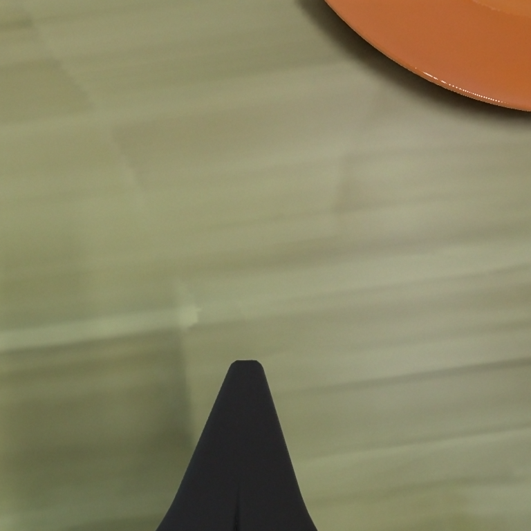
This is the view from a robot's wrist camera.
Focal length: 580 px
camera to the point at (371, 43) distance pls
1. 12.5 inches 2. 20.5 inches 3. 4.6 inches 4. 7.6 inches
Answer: 4
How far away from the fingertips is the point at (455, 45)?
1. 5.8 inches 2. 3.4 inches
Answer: 1
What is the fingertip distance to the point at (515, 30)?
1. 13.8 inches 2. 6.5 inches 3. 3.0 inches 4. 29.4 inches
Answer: 2
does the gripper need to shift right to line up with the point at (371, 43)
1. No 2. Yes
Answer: 2
